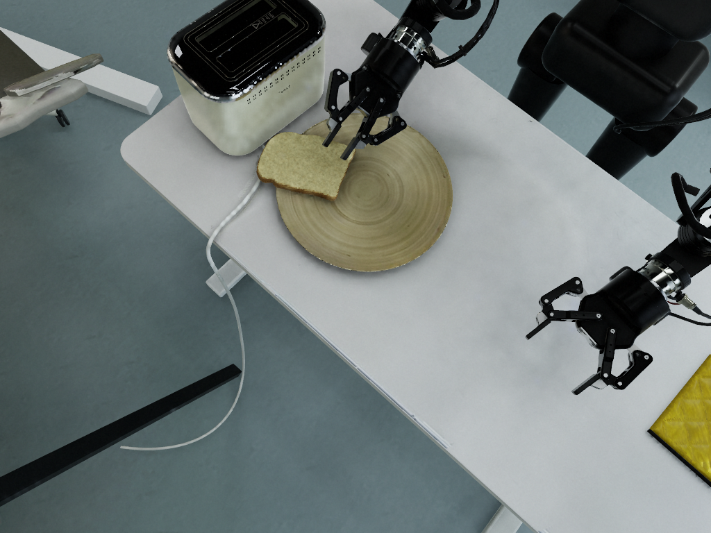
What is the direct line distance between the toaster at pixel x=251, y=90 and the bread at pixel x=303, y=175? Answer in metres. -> 0.165 meters
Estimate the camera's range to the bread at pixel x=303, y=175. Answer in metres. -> 0.901 meters
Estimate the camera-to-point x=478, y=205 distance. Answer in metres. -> 0.949 meters
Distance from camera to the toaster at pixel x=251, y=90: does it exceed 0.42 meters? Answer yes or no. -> yes
